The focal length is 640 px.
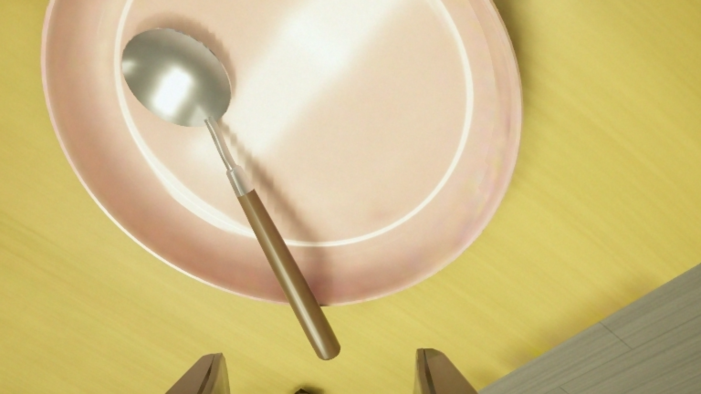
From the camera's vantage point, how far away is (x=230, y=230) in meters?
0.348

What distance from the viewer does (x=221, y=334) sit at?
0.407 meters

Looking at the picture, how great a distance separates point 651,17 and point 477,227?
4.49 inches

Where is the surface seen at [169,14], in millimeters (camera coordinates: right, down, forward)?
(-79, -80, 280)

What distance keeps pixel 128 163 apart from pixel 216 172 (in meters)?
0.045

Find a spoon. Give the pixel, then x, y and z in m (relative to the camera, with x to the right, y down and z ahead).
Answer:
[167,57], at (-0.083, -0.063, 0.288)

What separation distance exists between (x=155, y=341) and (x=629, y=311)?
3.739 feet

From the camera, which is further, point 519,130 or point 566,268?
point 566,268

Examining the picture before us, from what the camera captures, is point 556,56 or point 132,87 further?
point 132,87

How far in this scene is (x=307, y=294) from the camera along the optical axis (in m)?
0.324

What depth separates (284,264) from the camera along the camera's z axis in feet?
1.044

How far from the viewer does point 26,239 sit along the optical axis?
0.378m

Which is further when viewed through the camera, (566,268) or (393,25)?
(566,268)

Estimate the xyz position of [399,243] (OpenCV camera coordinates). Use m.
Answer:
(0.026, 0.024, 0.335)

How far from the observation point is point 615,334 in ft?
4.428

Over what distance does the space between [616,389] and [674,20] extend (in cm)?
137.9

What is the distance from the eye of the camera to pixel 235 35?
28.2 centimetres

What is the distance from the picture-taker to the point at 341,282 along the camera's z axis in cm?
34.3
